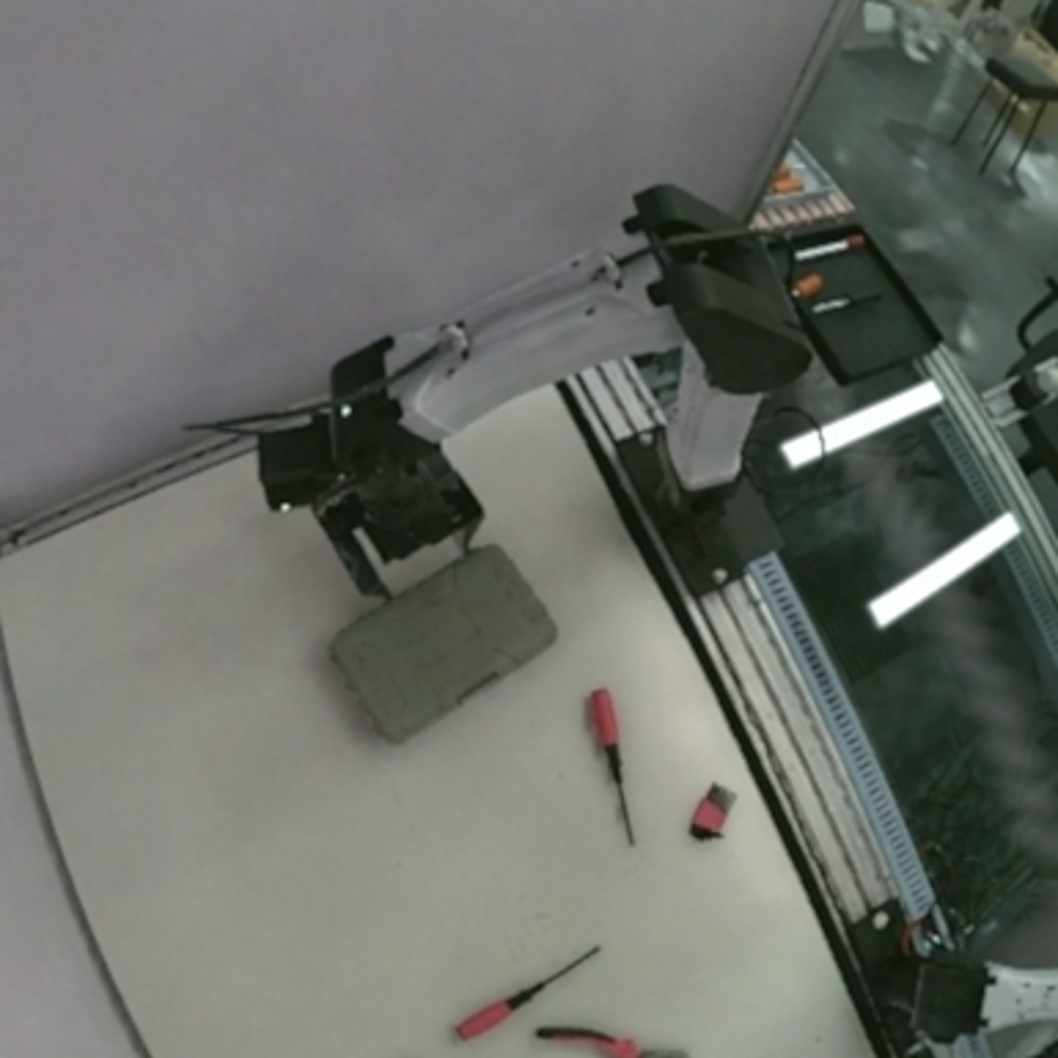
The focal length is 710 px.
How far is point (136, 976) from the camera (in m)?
0.549
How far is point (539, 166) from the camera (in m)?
0.634
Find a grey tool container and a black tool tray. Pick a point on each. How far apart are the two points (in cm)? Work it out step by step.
Grey tool container: at (474, 608), depth ≈ 67.2 cm
Black tool tray: at (853, 331), depth ≈ 90.1 cm
Offset in the image plane ≈ 62.2 cm
Depth offset = 90.1 - 67.2 = 22.9 cm
Total distance = √(offset in the image plane² + depth offset²) = √(62.2² + 22.9²) = 66.3 cm
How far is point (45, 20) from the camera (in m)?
0.292
